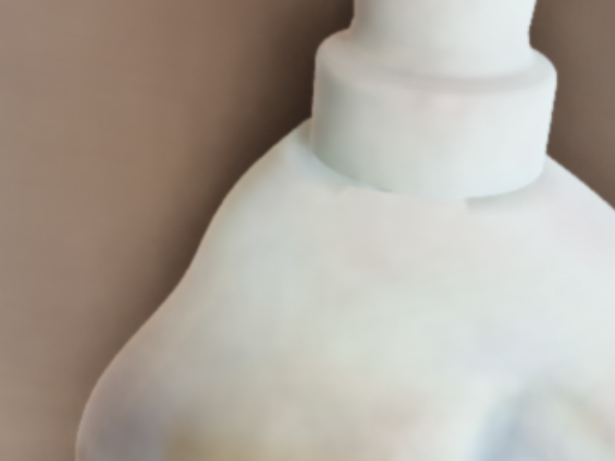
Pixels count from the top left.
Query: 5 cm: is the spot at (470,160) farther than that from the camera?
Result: yes
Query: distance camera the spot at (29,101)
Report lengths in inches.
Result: It's 4.6 in away.
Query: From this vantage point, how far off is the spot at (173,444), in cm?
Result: About 10.0 cm.
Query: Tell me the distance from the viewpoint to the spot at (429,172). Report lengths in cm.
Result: Approximately 8.9 cm.
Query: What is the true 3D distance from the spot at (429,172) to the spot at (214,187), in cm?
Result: Somewhere around 3.7 cm.
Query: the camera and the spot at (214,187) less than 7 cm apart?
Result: no
